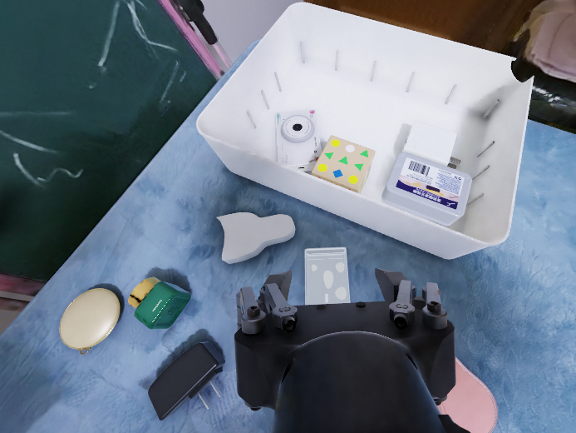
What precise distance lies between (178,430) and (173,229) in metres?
0.20

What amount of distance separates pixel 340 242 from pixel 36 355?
32.9 cm

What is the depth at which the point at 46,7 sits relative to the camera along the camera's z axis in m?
0.39

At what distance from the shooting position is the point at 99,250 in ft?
1.17

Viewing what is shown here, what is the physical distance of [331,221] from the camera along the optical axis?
32.6cm

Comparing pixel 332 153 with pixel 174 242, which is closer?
pixel 332 153

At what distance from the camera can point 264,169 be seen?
29.1 cm

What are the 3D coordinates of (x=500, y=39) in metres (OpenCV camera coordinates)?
(0.886, -0.734, 0.933)

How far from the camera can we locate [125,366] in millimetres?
304

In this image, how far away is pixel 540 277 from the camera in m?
0.27

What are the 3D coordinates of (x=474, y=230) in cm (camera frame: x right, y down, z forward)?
(20.4, 1.3, 26.4)

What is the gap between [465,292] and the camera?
27.5 cm

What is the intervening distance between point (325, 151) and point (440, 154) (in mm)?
147

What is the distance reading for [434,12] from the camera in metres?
1.01

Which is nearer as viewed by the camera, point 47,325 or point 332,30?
point 47,325

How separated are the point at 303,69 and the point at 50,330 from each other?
45.8 centimetres

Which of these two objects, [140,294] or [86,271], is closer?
[140,294]

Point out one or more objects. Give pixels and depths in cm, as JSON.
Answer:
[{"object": "floss pick box", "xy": [411, 191], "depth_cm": 28.7}, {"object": "green bottle", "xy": [166, 310], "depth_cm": 28.8}, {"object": "round case", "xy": [76, 328], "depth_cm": 30.6}]
